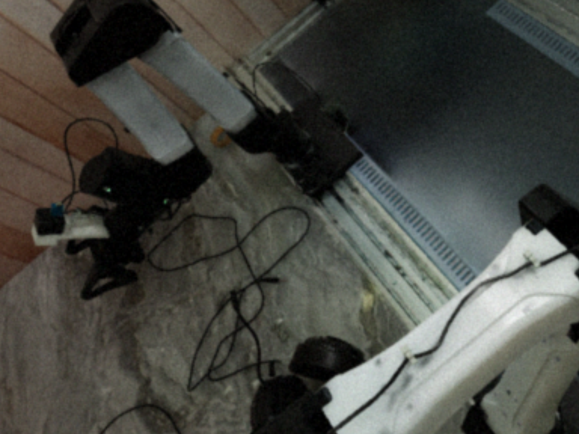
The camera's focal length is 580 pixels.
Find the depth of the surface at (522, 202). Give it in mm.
around 363mm

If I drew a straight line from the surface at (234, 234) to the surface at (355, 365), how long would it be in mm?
around 384mm

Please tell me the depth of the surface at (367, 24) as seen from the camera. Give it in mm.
around 1128mm

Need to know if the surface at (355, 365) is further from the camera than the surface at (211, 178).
no

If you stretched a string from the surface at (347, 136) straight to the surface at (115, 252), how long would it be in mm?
around 401mm

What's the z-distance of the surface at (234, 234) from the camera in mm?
around 1080mm

